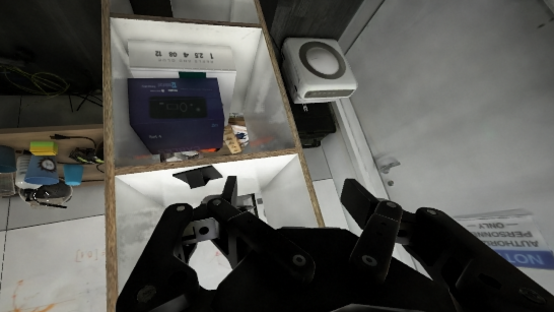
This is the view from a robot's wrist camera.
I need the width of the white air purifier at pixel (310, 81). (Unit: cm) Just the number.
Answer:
48.1
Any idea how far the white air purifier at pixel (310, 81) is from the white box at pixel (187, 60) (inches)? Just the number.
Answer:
38.2
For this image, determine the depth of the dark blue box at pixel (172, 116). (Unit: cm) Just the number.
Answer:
38.1
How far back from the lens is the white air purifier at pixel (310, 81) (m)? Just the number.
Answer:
1.171
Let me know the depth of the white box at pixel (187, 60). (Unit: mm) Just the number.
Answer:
401
